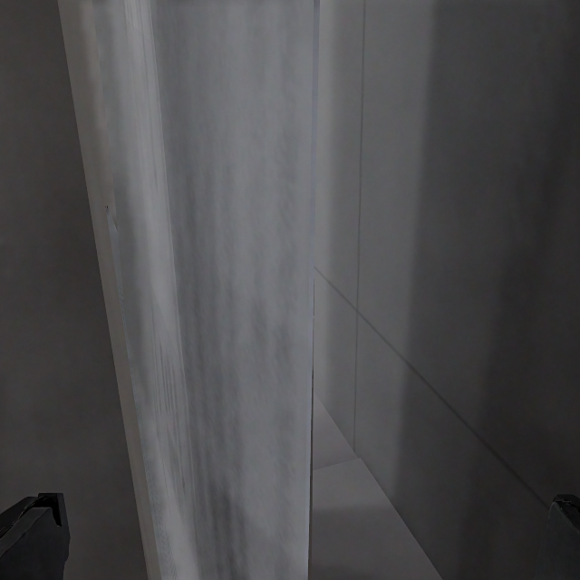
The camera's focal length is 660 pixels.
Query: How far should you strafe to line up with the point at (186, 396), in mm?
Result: The side offset from the fingertips to the point at (186, 396) works out to 20 mm left.
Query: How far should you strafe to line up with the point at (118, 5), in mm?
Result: The side offset from the fingertips to the point at (118, 5) works out to 35 mm left.
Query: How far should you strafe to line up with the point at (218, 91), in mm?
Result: The side offset from the fingertips to the point at (218, 91) works out to 9 mm left.
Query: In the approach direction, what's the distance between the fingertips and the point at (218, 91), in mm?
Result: Looking down the gripper's axis, the fingertips are behind the point at (218, 91) by 6 mm.
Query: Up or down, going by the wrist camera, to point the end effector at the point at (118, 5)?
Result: Aiming the end effector at the point at (118, 5) requires, in the camera image, a move up.
